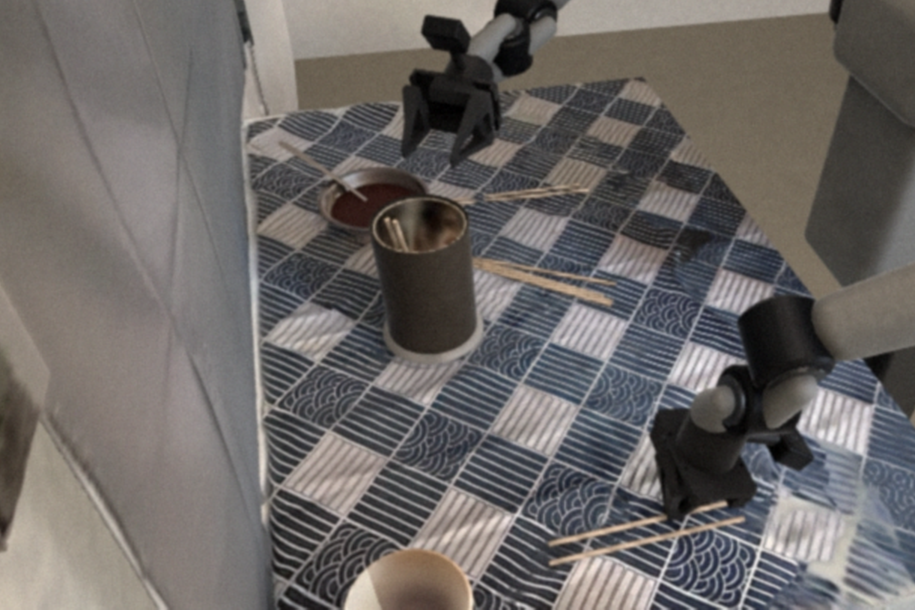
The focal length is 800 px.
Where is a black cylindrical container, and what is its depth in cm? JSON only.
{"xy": [443, 268], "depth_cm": 86.0}
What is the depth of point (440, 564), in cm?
68.3
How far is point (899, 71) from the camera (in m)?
0.866
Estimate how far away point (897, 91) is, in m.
0.873
